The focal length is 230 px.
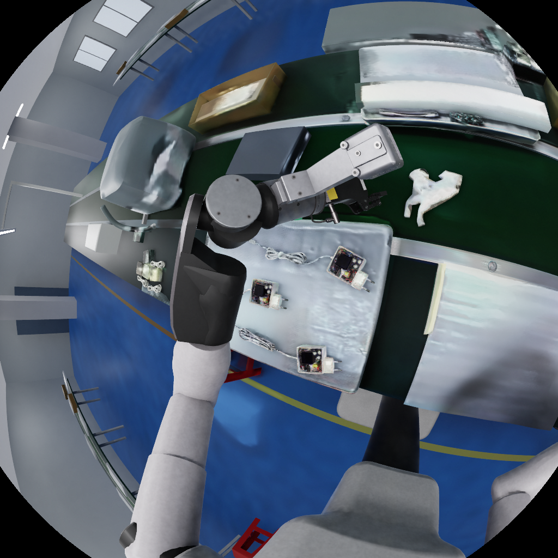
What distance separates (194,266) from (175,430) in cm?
24.3

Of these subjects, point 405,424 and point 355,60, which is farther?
point 355,60

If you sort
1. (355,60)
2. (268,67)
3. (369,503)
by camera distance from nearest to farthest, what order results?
(369,503) → (355,60) → (268,67)

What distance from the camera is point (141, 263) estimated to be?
2.961ft

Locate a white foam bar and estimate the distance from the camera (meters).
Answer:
[387,92], 0.381 meters

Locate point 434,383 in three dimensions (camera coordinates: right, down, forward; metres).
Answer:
(0.330, 0.223, 0.379)

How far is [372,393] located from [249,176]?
96.8 cm

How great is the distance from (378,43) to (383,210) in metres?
0.64

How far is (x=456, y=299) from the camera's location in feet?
1.22

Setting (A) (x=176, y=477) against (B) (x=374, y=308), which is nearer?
(A) (x=176, y=477)

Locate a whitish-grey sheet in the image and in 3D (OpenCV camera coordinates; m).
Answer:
[516, 323], at (0.492, 0.092, 0.292)

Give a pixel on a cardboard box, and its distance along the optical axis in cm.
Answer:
(220, 105), 66.4 cm

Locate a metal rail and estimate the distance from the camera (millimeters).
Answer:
(468, 260), 359 millimeters

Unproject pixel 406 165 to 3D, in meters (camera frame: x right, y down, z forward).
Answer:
(0.292, -0.258, 0.429)

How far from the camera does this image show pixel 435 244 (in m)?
0.40

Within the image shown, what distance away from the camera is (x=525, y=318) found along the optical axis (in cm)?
27.9

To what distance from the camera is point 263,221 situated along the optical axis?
260mm

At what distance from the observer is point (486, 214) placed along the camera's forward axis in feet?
1.11

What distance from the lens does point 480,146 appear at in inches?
12.96

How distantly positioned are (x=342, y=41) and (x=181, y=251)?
2.896 ft

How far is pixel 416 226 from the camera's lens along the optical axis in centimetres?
42.3
